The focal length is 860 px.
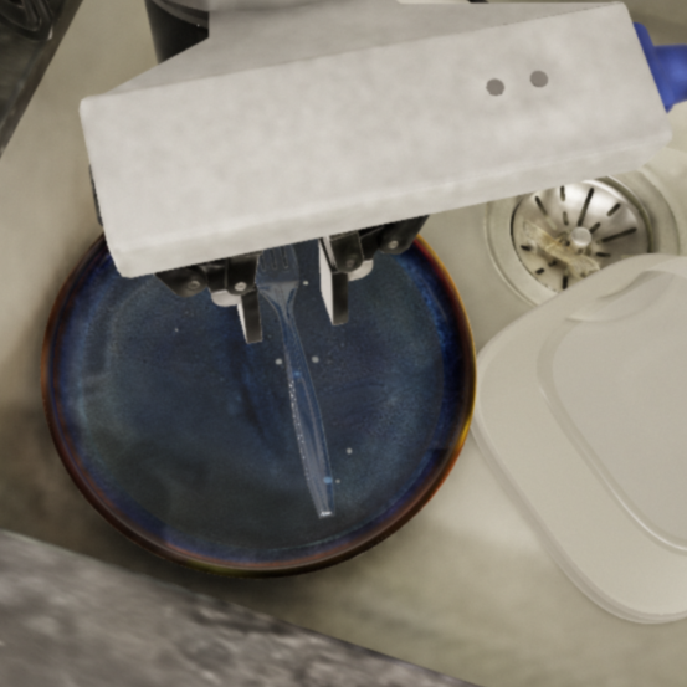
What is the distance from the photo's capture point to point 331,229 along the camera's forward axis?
0.203 metres

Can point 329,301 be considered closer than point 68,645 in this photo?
No

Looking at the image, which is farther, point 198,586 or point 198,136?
point 198,586

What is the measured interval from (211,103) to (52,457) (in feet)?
0.974

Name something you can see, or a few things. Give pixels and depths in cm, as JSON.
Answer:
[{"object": "clear plastic fork", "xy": [307, 440], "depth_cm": 42.8}]

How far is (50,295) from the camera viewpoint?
1.440 feet

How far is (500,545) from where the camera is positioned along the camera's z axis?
1.454 feet

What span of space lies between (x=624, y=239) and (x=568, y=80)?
1.134 feet

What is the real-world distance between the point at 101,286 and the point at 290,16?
10.67 inches

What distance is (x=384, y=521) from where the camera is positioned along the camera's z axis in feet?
1.361

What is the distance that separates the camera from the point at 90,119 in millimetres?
188

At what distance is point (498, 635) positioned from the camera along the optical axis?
427mm

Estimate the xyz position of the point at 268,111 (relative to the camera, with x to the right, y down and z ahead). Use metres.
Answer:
(-0.017, -0.052, 0.194)

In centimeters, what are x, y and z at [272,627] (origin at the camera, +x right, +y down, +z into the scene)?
(-2.3, 9.3, 28.2)

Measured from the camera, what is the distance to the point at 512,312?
49.1 centimetres

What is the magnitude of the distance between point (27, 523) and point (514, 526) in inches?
9.64

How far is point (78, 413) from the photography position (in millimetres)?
427

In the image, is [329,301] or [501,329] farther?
[501,329]
